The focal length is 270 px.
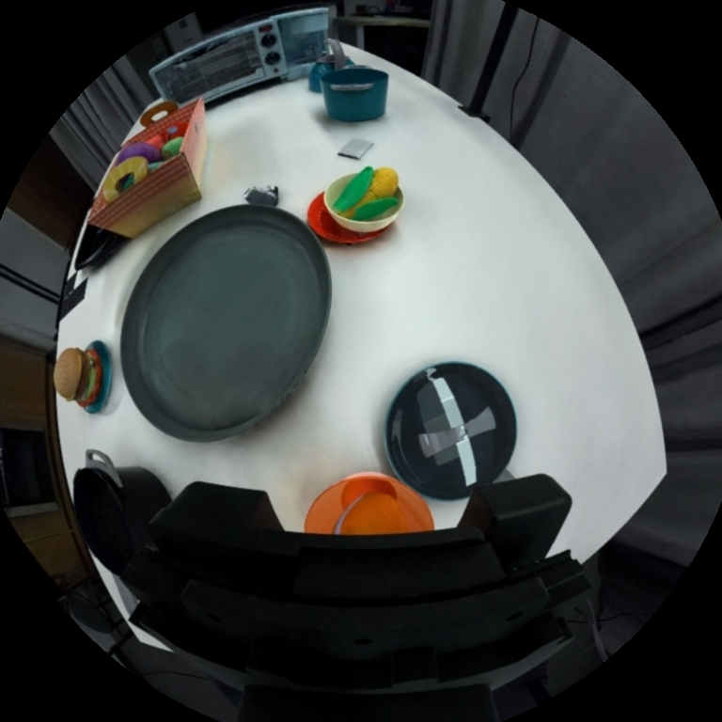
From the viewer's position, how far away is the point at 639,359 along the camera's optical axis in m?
0.226

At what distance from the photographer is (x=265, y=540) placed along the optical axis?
33 mm

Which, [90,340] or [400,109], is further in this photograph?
[400,109]

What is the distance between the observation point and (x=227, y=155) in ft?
1.052

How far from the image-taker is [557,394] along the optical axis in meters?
0.224

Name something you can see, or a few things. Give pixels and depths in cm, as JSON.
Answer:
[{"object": "round cookware", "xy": [472, 426], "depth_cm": 18.0}, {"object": "teal pot", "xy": [360, 94], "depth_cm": 26.5}, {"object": "grey plate", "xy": [215, 338], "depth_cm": 24.0}, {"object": "toy burger top bun", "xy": [67, 362], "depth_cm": 18.2}, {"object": "checkered basket", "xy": [166, 181], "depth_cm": 22.7}]

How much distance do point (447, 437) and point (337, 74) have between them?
1.913ft

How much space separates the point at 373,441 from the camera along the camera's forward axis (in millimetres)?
223

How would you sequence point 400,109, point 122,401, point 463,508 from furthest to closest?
point 400,109
point 122,401
point 463,508

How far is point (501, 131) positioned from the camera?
2.381ft

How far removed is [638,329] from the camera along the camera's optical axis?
53.1 centimetres

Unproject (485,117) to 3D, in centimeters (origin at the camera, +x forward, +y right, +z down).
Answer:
(33.4, 25.1, -49.1)

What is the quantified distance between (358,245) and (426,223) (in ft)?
0.277

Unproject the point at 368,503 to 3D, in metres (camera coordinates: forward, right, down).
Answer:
(0.123, 0.004, 0.073)

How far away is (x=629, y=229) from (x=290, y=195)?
3.126 ft

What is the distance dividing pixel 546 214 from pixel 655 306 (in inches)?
25.31

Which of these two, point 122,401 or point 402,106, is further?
point 402,106

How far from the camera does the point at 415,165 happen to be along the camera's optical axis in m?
0.294
